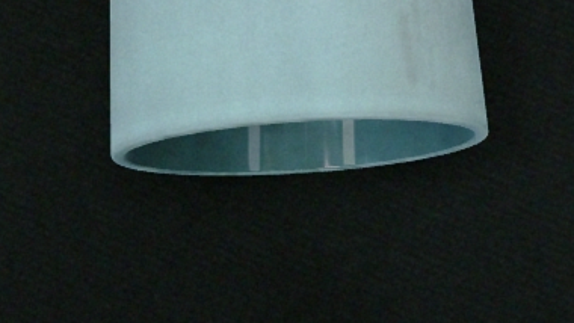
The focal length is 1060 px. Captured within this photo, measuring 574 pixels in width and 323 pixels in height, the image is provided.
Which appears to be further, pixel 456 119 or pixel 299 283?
pixel 299 283

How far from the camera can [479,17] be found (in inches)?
9.43

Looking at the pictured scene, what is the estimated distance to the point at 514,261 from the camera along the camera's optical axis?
0.766ft

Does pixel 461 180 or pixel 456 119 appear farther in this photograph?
pixel 461 180

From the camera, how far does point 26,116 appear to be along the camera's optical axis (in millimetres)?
241

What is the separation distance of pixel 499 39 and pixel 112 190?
3.69 inches

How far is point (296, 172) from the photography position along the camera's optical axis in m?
0.235

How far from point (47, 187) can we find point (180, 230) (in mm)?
32

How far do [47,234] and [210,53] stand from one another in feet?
0.279

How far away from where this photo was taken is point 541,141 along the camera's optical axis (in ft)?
0.775

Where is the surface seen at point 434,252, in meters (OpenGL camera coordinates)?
(0.032, -0.020, -0.234)

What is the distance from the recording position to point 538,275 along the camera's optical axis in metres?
0.233

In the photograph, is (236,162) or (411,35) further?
(236,162)

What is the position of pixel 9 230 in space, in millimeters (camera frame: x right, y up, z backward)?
(-62, -15, -238)

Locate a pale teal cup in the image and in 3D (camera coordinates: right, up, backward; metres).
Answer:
[251, 52], at (-0.006, 0.018, -0.169)

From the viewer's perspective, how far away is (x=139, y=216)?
23.7cm

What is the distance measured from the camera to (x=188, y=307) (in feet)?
0.771
